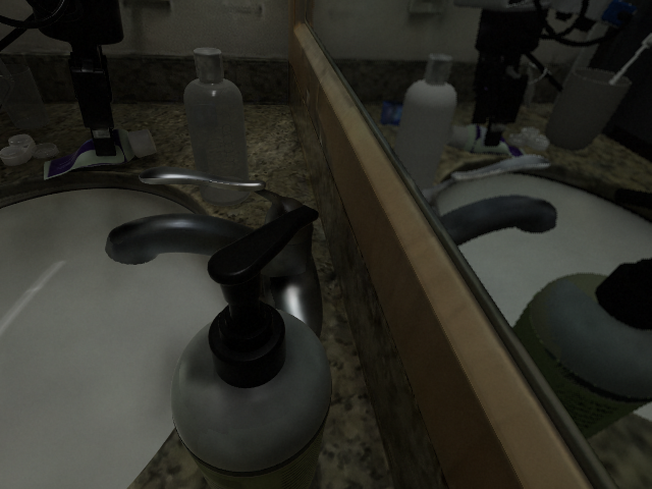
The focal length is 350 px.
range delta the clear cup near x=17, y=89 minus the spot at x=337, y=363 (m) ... 0.204
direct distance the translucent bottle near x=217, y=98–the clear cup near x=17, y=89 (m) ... 0.359
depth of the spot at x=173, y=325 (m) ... 0.465
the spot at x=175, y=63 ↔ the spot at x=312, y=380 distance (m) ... 0.618
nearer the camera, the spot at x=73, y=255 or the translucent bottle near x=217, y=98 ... translucent bottle near x=217, y=98
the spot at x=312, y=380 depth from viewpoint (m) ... 0.135
